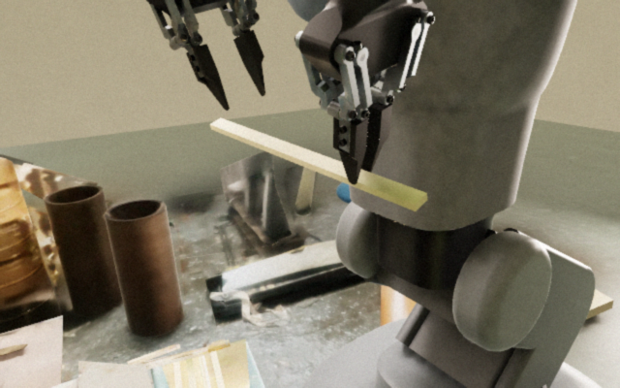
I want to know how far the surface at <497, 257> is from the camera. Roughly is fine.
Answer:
47 cm.
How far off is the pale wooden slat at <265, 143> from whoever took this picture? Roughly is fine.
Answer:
40 cm.
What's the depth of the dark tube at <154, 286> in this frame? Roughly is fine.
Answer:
135 cm.
